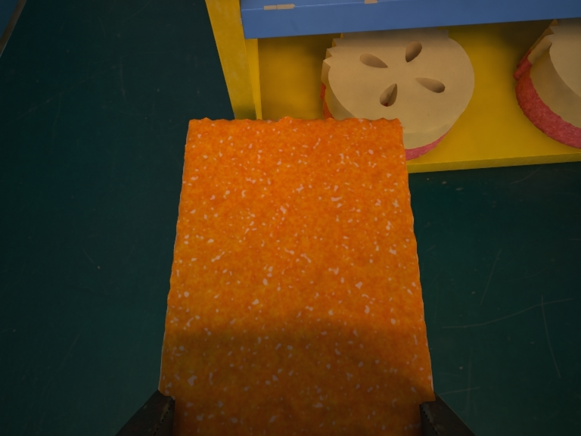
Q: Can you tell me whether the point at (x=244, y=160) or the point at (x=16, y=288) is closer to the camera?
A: point at (x=244, y=160)
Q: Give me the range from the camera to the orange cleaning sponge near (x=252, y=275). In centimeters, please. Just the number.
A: 9.1
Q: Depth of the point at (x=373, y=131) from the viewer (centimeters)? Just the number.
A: 10.4
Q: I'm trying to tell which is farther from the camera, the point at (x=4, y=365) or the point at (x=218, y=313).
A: point at (x=4, y=365)
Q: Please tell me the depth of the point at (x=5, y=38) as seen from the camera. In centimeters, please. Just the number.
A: 39.0
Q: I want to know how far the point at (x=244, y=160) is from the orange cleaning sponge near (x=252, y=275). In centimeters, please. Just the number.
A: 3.5
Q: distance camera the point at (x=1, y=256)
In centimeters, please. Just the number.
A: 23.5
